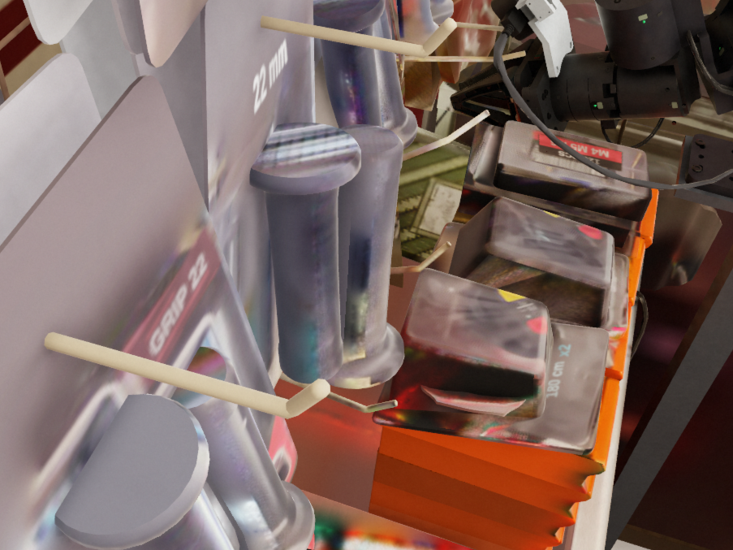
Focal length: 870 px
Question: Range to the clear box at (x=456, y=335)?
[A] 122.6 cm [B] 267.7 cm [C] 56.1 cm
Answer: [C]

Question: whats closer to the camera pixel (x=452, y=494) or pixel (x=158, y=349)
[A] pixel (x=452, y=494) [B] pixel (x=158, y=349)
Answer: [B]

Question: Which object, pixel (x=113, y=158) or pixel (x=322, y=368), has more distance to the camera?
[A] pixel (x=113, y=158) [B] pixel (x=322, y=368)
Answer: [B]

